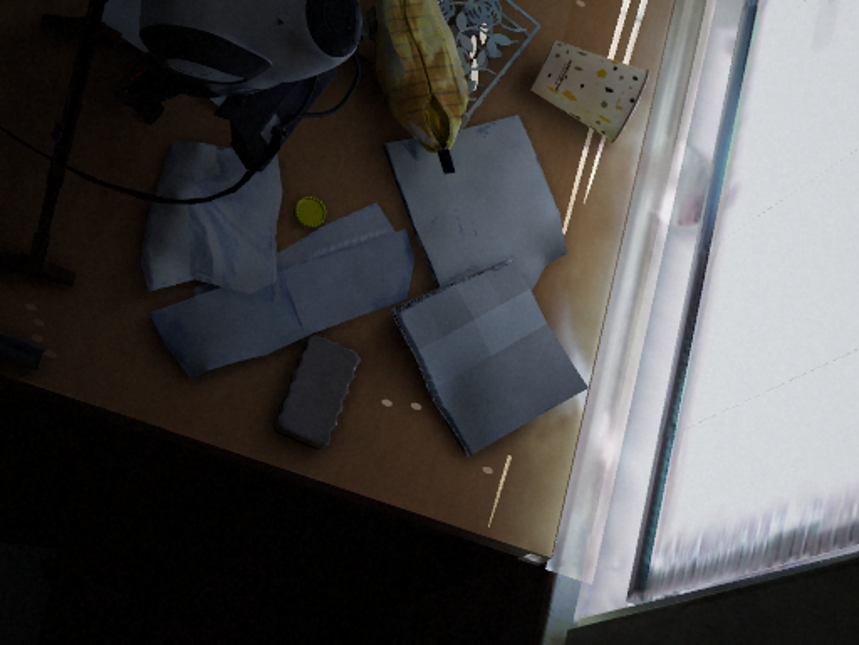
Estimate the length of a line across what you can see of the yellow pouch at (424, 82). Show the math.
Physical span ≈ 8.7 cm
Edge pixels: (386, 94), (463, 72)
Span in the image = √((463 - 386)² + (94 - 72)²) = 80 px
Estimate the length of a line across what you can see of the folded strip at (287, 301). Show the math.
Physical span ≈ 7.5 cm
Edge pixels: (277, 270), (300, 339)
Span in the image = √((300 - 277)² + (339 - 270)²) = 73 px
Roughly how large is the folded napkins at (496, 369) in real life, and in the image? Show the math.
Physical span ≈ 16.4 cm
Edge pixels: (448, 284), (526, 422)
Span in the image = √((526 - 448)² + (422 - 284)²) = 159 px
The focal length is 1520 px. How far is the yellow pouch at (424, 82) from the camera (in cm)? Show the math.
Depth = focal length × physical span / span in the image = 1520 × 8.7 / 80 = 165.3 cm
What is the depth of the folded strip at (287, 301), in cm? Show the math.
Depth = focal length × physical span / span in the image = 1520 × 7.5 / 73 = 156.2 cm
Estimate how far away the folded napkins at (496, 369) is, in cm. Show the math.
Depth = focal length × physical span / span in the image = 1520 × 16.4 / 159 = 156.8 cm
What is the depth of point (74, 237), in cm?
148.2
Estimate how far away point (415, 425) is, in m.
1.540
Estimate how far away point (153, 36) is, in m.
1.235
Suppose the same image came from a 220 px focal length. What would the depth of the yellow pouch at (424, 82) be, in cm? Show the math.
Depth = focal length × physical span / span in the image = 220 × 8.7 / 80 = 23.9 cm
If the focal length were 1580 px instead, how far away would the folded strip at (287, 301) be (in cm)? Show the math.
Depth = focal length × physical span / span in the image = 1580 × 7.5 / 73 = 162.3 cm
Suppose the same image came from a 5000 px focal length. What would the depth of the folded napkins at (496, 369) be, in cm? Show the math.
Depth = focal length × physical span / span in the image = 5000 × 16.4 / 159 = 515.7 cm
